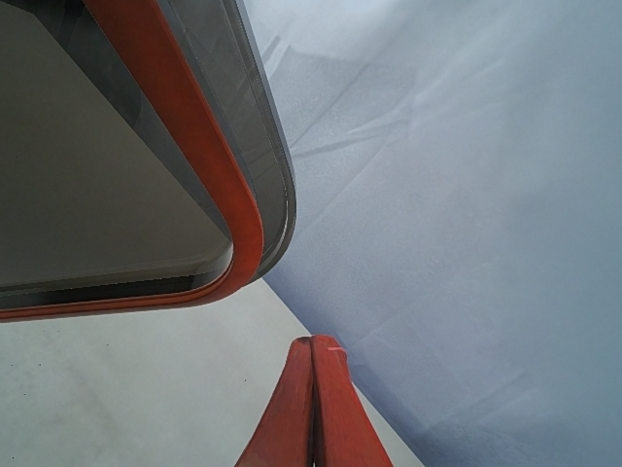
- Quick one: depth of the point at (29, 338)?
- About 0.274 metres
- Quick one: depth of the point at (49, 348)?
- About 0.278 metres
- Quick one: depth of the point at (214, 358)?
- About 0.388 metres
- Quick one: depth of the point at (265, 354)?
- About 0.451 metres
